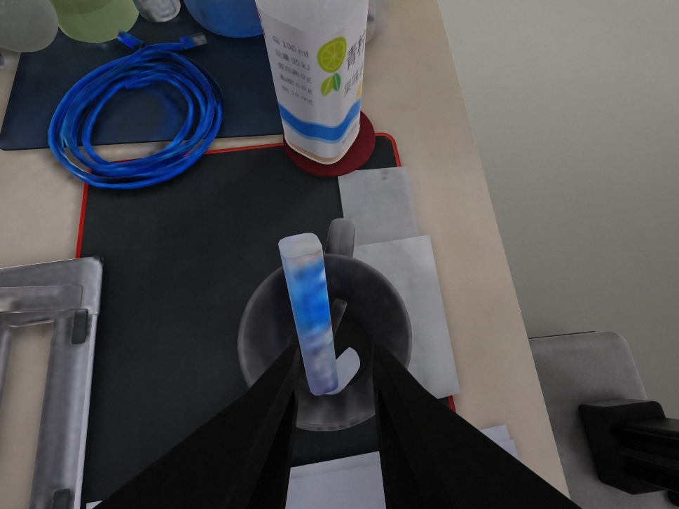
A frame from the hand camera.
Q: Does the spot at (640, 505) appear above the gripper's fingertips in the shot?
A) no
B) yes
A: A) no
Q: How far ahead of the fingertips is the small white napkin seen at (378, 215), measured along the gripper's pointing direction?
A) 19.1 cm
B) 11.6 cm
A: A) 19.1 cm
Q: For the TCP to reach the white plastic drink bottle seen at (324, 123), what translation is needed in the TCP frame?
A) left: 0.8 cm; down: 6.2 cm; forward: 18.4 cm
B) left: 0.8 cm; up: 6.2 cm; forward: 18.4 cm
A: B) left: 0.8 cm; up: 6.2 cm; forward: 18.4 cm
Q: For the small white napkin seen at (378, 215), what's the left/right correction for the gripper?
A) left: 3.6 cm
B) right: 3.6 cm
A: B) right: 3.6 cm
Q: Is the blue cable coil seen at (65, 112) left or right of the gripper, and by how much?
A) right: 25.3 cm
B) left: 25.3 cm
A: B) left: 25.3 cm
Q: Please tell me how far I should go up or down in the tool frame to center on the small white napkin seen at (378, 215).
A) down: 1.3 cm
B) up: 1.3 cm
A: A) down: 1.3 cm
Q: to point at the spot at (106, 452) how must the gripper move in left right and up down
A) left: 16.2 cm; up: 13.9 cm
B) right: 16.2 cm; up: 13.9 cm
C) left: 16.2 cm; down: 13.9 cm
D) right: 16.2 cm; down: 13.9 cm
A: C) left: 16.2 cm; down: 13.9 cm
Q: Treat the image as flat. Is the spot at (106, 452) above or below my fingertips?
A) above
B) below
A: B) below
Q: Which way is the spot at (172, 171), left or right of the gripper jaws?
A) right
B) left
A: B) left
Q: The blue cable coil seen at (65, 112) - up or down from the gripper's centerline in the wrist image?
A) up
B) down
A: A) up
